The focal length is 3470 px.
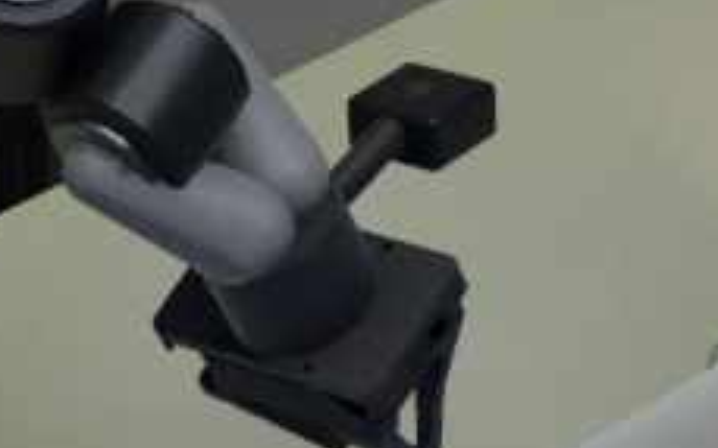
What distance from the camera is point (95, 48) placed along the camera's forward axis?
3.892 ft

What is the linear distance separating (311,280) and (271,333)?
0.029m

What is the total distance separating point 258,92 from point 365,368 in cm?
10.5

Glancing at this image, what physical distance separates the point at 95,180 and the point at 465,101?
0.547 ft

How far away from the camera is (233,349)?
4.101 feet

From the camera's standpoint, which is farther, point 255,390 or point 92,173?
point 255,390

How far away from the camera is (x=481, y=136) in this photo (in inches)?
50.83

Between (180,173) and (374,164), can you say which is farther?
(374,164)

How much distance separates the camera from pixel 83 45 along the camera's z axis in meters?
1.176

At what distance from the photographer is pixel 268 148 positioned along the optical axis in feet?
3.951

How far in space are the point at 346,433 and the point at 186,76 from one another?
152 mm

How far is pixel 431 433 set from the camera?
4.280 feet

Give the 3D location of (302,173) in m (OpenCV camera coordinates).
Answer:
(-0.020, -0.017, 1.207)

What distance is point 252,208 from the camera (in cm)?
119.6

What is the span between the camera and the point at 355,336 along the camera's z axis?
123.5cm

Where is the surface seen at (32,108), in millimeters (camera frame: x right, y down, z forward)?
(-196, -70, 2094)

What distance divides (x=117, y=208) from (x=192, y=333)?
0.303ft

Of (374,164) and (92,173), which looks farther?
(374,164)

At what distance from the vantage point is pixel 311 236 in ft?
3.970

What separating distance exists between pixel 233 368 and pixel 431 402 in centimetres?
8.3

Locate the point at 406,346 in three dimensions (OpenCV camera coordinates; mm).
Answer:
(17, 43, 1225)
